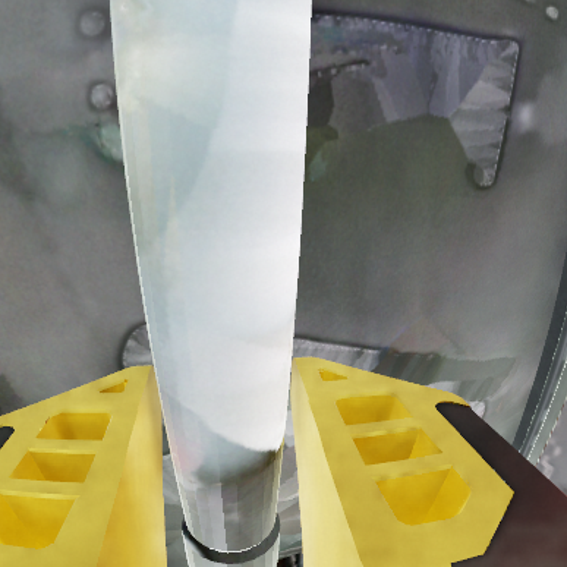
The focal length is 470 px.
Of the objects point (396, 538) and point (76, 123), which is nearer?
point (396, 538)

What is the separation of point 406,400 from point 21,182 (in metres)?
0.096

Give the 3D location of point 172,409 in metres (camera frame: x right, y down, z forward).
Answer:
(-0.021, 0.024, 0.087)

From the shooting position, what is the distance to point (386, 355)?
170 mm

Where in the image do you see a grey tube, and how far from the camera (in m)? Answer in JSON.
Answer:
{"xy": [185, 95], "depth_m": 0.065}

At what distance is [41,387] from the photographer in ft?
0.432

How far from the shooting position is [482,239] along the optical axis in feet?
0.509

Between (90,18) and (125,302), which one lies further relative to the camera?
(125,302)

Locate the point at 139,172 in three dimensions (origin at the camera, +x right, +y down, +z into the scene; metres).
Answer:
(-0.022, -0.017, 0.069)

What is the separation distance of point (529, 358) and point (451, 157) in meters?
0.127

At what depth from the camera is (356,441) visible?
0.216 ft

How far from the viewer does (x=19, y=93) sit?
88 millimetres

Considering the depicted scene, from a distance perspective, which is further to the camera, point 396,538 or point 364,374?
point 364,374

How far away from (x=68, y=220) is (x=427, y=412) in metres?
0.091

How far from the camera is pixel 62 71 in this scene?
8.9cm

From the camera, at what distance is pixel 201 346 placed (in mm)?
80

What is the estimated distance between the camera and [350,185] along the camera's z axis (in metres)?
0.127
